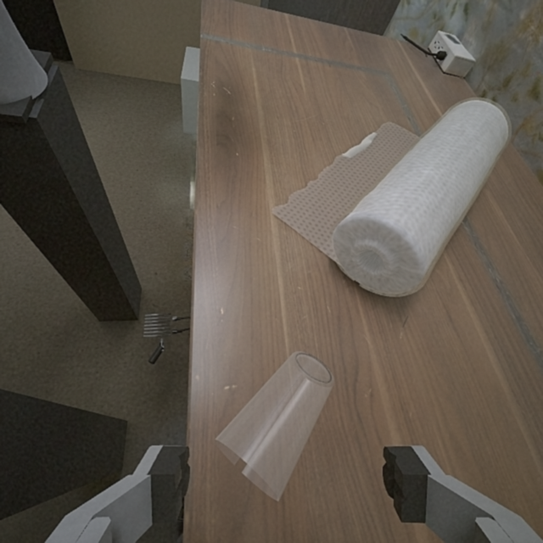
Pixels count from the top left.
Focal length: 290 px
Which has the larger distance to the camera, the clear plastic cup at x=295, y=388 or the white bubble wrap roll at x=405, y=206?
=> The white bubble wrap roll.
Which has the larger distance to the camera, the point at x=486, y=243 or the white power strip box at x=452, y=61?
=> The white power strip box at x=452, y=61.
